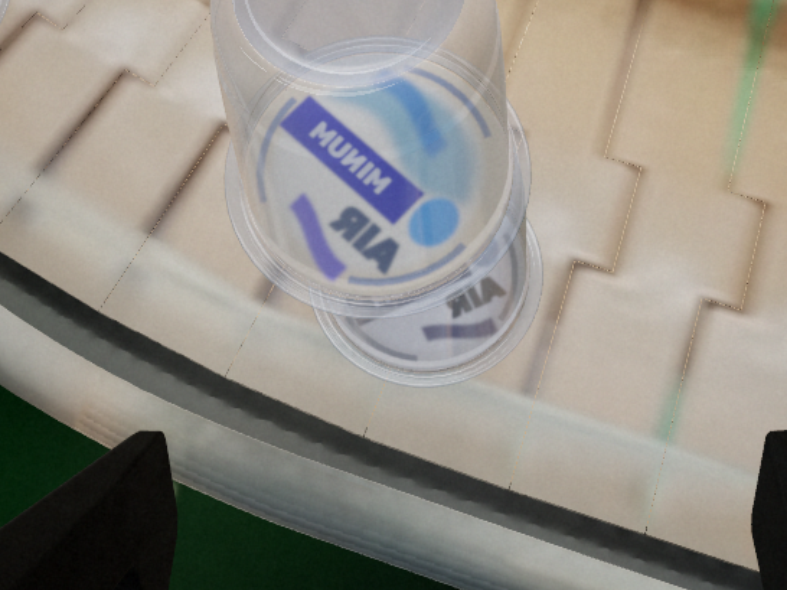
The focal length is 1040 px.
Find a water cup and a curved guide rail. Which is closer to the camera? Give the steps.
Water cup: at (395, 31), depth ≈ 16.2 cm
Curved guide rail: at (232, 473), depth ≈ 23.9 cm
Comparison: 16.2 < 23.9
Closer to the camera: water cup
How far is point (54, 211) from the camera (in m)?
0.317
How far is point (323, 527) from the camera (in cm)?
23.5
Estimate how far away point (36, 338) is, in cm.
25.2
